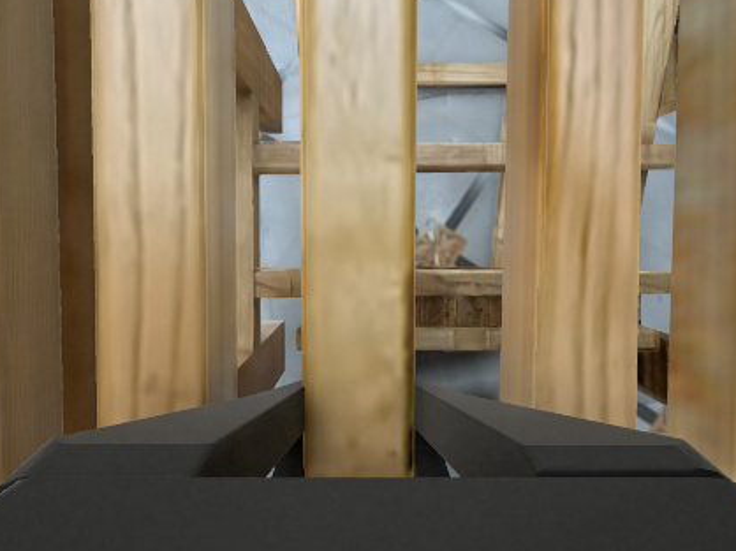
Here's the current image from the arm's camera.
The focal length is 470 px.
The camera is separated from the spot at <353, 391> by 4.0 in.
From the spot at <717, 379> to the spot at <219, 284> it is 4.6 in.
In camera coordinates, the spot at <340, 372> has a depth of 4.0 in.
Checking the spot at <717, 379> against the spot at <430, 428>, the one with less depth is the spot at <430, 428>.
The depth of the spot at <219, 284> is 4.3 in.
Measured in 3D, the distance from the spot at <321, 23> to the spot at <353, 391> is 3.1 in.
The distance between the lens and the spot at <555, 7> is 3.8 in.
